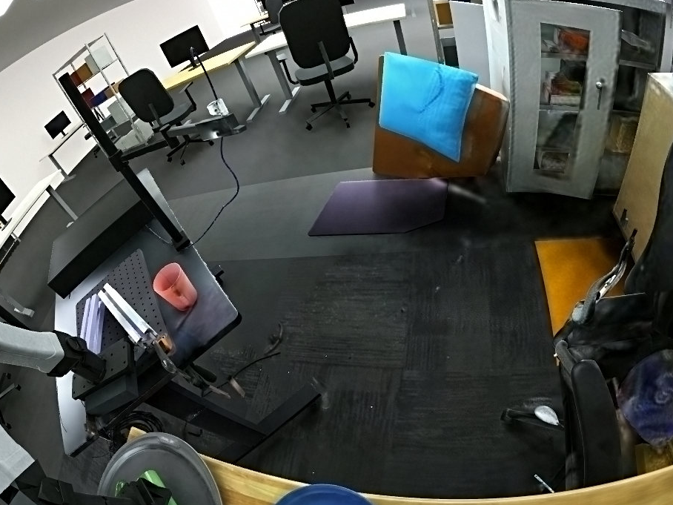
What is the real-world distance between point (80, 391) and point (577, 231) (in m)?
1.991

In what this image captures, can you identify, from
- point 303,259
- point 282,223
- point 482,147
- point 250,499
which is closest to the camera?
point 250,499

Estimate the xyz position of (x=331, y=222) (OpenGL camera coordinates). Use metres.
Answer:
(-0.027, 0.172, -1.874)

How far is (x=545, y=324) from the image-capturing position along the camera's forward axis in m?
1.151

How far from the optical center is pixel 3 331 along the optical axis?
1.018 feet

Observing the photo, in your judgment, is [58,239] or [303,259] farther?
[303,259]

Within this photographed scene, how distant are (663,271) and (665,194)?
17.5 cm

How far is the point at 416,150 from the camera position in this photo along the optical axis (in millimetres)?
1740

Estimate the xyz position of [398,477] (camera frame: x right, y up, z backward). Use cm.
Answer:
(22.0, -78.4, -96.3)

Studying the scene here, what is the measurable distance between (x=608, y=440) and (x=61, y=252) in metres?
1.652

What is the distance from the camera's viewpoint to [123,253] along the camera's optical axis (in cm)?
95.3

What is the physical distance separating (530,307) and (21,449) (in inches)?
61.07

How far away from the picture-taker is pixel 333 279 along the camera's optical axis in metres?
1.621

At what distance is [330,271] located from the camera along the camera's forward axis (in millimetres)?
1660

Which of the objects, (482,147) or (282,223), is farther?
(282,223)

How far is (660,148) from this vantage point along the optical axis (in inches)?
32.58

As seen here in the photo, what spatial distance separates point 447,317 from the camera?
4.328 ft
